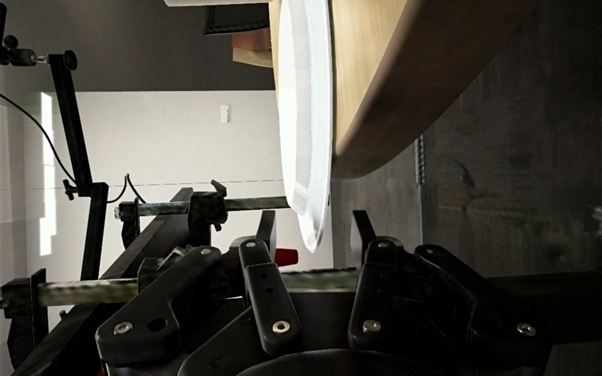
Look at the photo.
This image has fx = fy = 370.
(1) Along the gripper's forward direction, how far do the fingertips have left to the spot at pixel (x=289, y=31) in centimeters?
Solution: 2.6
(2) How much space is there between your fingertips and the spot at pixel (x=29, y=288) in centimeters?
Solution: 18.2
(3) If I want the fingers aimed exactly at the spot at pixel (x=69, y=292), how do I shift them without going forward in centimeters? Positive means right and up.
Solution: [-15.4, -5.2]
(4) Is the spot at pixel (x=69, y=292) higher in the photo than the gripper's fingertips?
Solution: no
